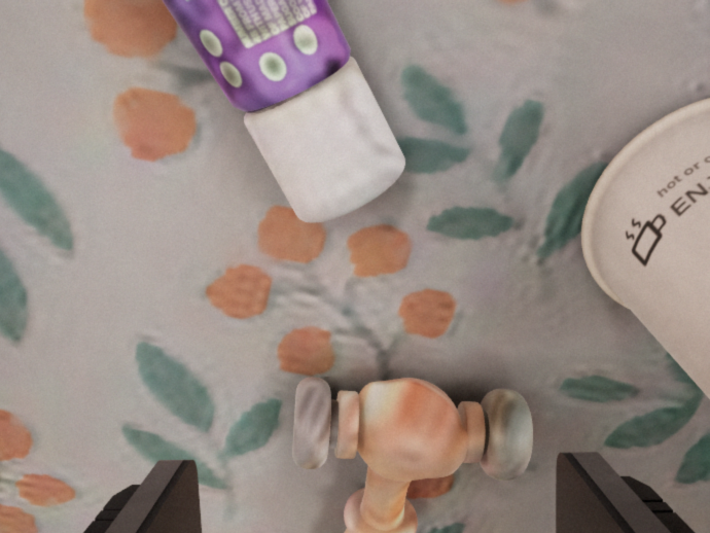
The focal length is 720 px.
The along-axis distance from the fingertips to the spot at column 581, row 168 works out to 8 cm.
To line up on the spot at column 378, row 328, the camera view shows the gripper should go up.
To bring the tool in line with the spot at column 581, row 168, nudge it right.
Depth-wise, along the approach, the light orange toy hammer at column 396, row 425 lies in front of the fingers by 8 cm.
